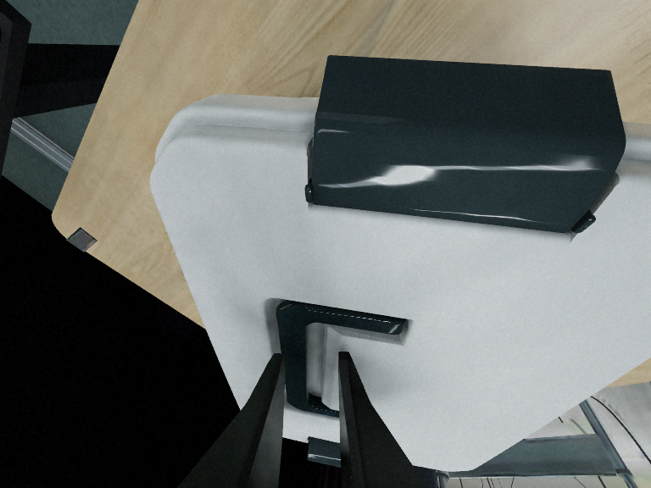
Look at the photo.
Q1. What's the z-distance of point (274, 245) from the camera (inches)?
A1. 3

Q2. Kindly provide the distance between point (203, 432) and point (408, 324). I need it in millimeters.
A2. 1428

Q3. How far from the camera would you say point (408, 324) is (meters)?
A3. 0.10

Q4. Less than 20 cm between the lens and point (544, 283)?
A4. yes

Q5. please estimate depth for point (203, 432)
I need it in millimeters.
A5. 1131

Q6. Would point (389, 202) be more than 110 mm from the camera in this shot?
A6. no

